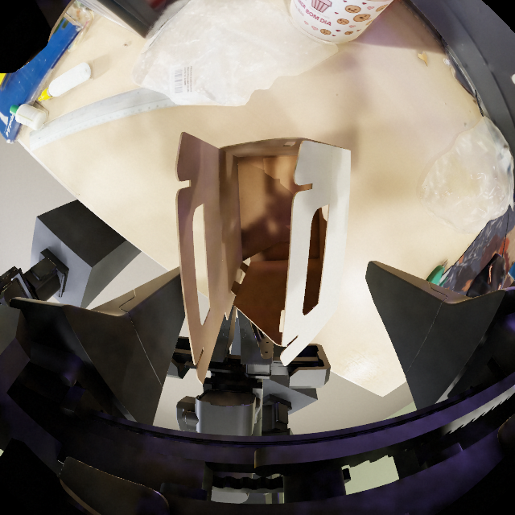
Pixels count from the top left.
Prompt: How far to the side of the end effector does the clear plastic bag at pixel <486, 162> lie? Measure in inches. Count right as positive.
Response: +9.9

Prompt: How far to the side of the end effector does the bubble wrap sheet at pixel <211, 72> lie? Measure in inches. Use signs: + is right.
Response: -2.3

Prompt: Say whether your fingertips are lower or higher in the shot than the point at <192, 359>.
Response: higher

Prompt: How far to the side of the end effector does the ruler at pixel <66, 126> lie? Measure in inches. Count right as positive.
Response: -10.2

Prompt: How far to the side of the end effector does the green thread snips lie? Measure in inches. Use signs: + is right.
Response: +10.2

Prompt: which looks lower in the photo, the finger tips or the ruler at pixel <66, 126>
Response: the finger tips

